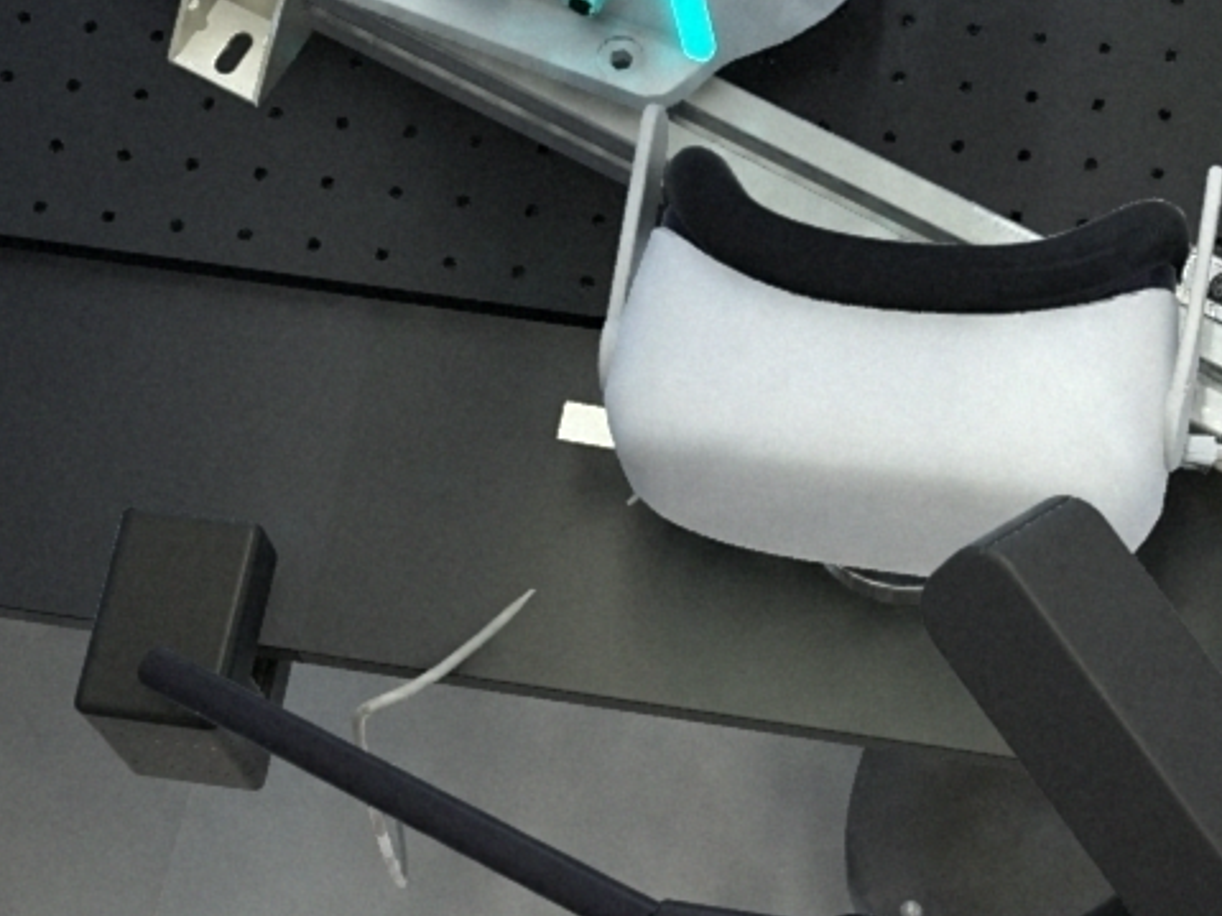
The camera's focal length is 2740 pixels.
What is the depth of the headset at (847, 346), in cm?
86.9
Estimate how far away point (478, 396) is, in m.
1.000
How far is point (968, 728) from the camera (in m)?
0.962
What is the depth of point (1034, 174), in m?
1.028
